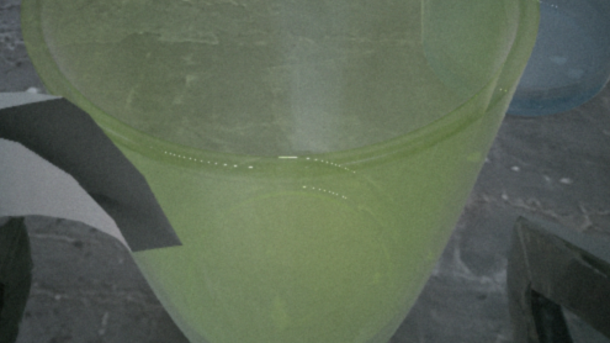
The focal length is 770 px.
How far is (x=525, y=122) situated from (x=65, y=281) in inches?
5.53

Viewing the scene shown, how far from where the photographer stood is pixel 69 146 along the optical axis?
0.018 metres

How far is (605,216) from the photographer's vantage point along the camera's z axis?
212 millimetres

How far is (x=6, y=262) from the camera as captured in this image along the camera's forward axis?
0.137 meters

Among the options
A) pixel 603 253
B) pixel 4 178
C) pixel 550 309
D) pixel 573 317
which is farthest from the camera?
pixel 573 317

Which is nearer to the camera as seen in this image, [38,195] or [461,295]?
[38,195]

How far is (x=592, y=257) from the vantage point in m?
0.106

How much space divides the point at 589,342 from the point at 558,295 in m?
0.083

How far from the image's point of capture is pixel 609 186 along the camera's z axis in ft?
0.719

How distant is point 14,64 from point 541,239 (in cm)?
19.1

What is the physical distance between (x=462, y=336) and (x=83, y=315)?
0.094 m

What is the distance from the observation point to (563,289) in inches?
4.43

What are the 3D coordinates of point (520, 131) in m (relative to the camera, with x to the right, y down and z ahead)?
(0.065, -0.012, 0.233)

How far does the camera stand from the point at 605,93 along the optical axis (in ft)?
0.800

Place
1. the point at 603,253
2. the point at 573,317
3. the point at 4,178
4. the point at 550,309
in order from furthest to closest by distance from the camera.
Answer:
1. the point at 573,317
2. the point at 550,309
3. the point at 603,253
4. the point at 4,178

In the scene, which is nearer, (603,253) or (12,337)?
(603,253)

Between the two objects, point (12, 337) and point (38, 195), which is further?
point (12, 337)

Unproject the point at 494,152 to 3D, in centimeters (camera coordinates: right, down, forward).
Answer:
(5.6, -0.6, 22.8)

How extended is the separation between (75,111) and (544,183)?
0.707 ft

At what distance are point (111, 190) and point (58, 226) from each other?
0.202 metres

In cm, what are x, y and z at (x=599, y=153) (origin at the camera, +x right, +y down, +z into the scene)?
(8.7, -0.5, 22.7)

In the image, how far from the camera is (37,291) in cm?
19.7

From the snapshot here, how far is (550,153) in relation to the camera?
0.227m
